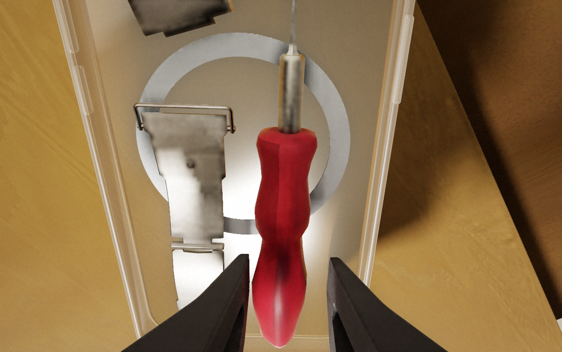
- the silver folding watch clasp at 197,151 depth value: 4 inches
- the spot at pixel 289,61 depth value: 3 inches
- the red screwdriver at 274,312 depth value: 4 inches
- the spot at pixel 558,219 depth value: 6 inches
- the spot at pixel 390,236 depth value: 4 inches
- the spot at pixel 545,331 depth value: 5 inches
